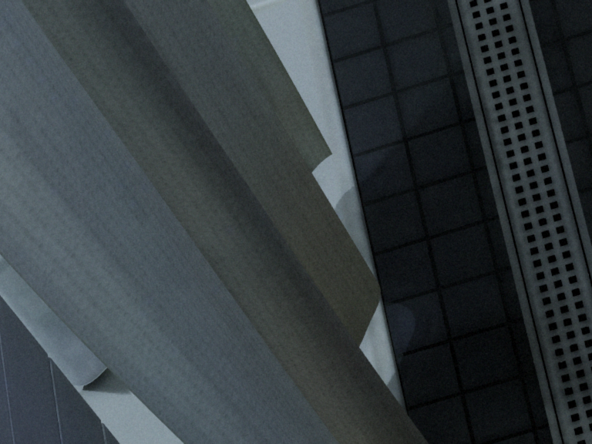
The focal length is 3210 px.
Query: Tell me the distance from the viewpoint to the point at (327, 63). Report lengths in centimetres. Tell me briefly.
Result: It's roughly 284 cm from the lens.
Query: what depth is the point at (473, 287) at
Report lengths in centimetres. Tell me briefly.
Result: Its depth is about 269 cm.
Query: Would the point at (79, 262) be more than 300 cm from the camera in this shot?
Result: no
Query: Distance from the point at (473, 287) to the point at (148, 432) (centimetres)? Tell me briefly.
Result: 61 cm
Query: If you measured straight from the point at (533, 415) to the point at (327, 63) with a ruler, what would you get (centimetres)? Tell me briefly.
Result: My estimate is 41 cm.
